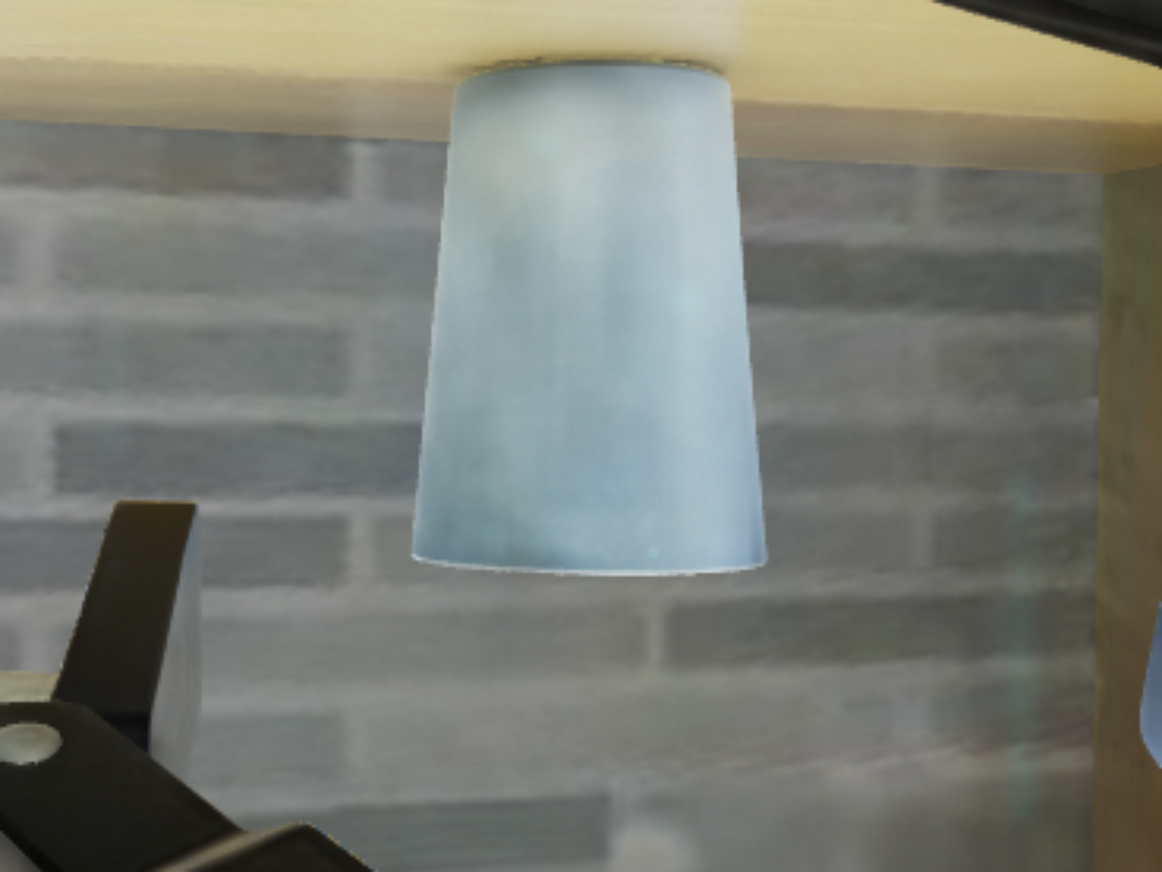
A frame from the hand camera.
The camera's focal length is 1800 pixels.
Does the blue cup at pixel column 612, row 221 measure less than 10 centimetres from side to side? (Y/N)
Y

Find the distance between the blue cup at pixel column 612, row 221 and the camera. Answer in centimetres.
22.8 centimetres

